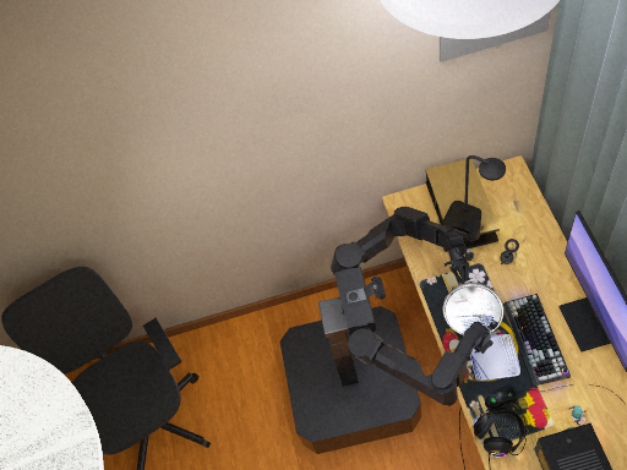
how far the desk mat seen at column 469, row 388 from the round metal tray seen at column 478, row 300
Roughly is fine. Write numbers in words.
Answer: Forty centimetres
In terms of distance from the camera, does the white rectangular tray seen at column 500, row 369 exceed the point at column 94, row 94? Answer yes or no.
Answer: Yes
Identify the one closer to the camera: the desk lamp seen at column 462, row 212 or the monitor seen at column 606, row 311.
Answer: The monitor
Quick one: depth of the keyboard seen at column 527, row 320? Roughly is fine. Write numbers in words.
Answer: Three hundred fourteen centimetres
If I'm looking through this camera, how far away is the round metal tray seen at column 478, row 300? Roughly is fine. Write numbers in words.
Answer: Three hundred twenty-four centimetres
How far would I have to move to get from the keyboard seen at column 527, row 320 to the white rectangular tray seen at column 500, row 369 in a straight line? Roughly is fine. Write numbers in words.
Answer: Twenty-four centimetres
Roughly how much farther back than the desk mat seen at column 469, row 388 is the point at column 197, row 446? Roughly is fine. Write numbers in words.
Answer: Eighty-one centimetres
